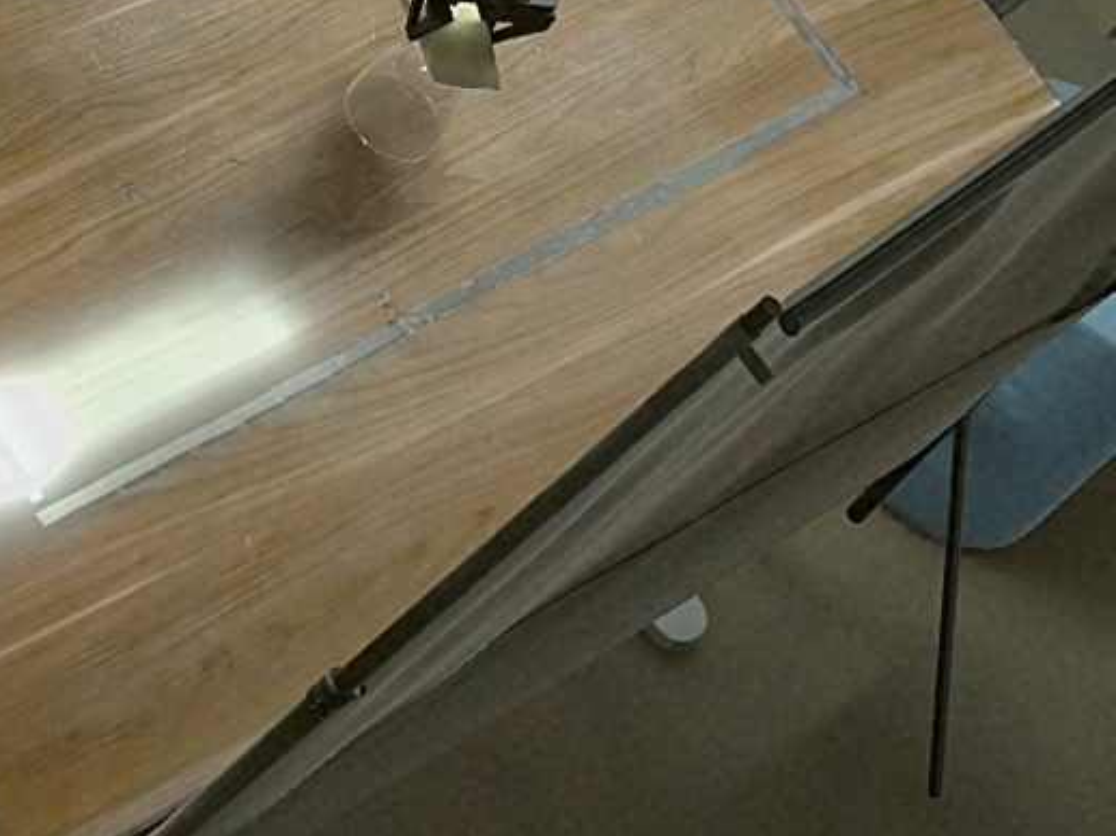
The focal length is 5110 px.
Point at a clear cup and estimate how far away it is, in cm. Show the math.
Pixel: (388, 106)
Endpoints: (366, 67), (441, 142)
Size in the image = sqrt((441 - 366)^2 + (142 - 67)^2) = 106 px
Physical size ≈ 9.2 cm
Distance from the camera = focal length * physical size / size in the image = 5110 * 9.2 / 106 = 443.5 cm
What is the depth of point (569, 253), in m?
4.45
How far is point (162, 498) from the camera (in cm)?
411.9
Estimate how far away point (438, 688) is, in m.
4.29
